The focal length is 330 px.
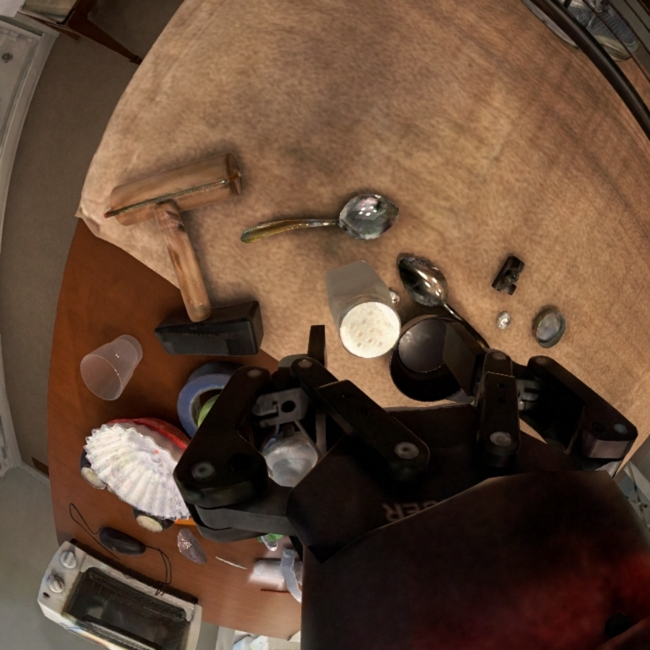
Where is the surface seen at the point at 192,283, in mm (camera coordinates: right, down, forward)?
(-111, -35, 263)

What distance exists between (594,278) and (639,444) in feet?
1.501

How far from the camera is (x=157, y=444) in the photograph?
29.6 centimetres

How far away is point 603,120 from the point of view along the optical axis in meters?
0.232

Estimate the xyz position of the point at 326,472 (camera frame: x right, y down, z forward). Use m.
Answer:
(0.000, 0.036, 0.076)

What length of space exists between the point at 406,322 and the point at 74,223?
50.85 inches

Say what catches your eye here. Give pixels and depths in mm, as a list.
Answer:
- white toaster oven (102, 608): 405 mm
- black computer mouse (124, 541): 459 mm
- black shoe rack (623, 94): 113 mm
- white fluted dish (129, 463): 356 mm
- black block (179, 338): 285 mm
- clear small cup (108, 384): 294 mm

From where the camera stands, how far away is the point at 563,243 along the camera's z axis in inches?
11.40

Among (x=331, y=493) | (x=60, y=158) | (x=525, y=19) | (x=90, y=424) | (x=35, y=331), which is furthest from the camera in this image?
(x=35, y=331)

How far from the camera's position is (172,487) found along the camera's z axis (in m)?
0.366

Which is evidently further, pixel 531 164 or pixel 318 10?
pixel 531 164

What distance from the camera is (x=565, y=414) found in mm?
100

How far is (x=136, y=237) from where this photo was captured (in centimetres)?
28.2

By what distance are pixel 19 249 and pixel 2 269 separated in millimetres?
189

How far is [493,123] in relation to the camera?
9.69 inches

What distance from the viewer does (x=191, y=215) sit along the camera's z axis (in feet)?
0.909

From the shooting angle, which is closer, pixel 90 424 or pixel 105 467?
pixel 105 467

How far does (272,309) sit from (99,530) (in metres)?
0.619
